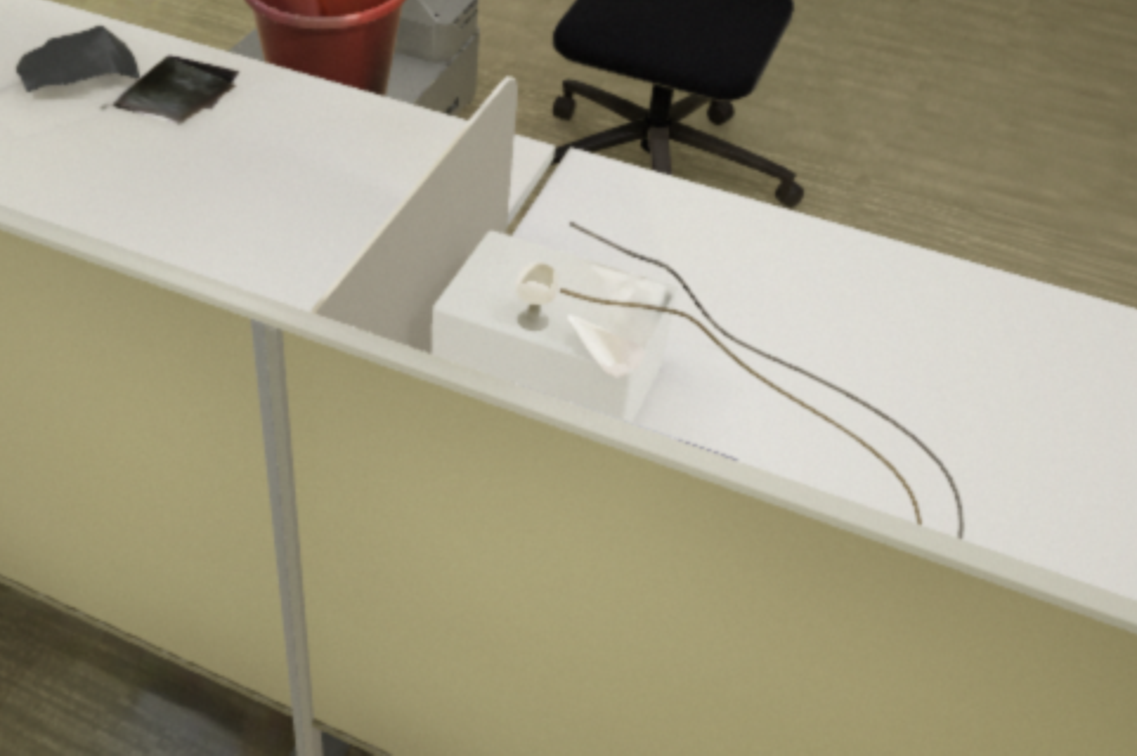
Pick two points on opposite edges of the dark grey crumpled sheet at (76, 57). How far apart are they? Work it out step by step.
Physical span: about 18.3 cm
Endpoints: (16, 65), (129, 50)
Apparent span = sqrt((129 - 16)^2 + (65 - 50)^2) = 114 px
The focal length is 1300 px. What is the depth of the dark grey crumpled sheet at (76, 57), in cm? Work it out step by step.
Distance from the camera = focal length * physical span / apparent span = 1300 * 18.3 / 114 = 208.7 cm
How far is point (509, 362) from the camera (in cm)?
152.3
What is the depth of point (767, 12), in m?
2.909
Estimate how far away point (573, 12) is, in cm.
289.8
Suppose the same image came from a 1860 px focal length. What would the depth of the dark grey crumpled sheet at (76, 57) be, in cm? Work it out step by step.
Distance from the camera = focal length * physical span / apparent span = 1860 * 18.3 / 114 = 298.6 cm
